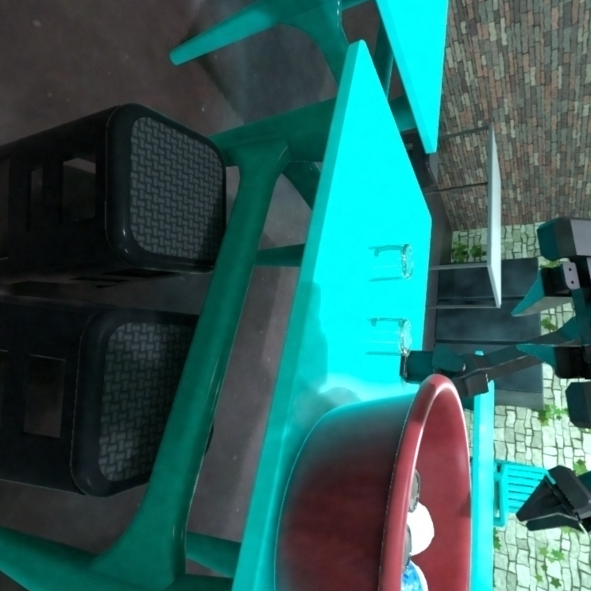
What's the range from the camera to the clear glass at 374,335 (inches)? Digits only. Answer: 27.0
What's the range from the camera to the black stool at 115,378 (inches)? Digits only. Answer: 23.0
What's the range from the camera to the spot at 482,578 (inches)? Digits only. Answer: 75.0
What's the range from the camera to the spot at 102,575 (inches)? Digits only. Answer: 21.7
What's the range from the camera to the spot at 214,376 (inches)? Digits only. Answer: 24.9
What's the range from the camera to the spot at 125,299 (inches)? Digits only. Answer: 42.4
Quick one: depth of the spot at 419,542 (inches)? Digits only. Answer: 24.2
